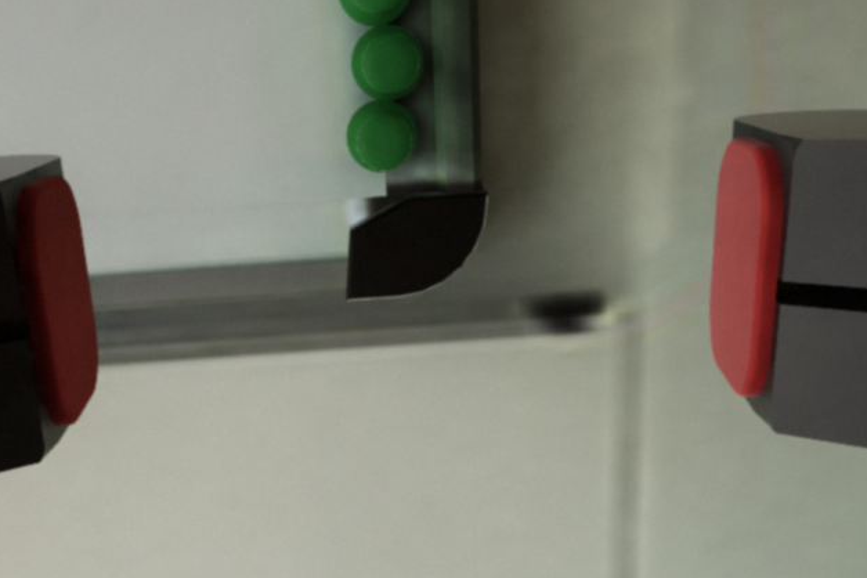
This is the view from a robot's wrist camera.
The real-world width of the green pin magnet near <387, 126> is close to 1.5cm.
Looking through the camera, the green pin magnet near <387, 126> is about 20.3cm away.
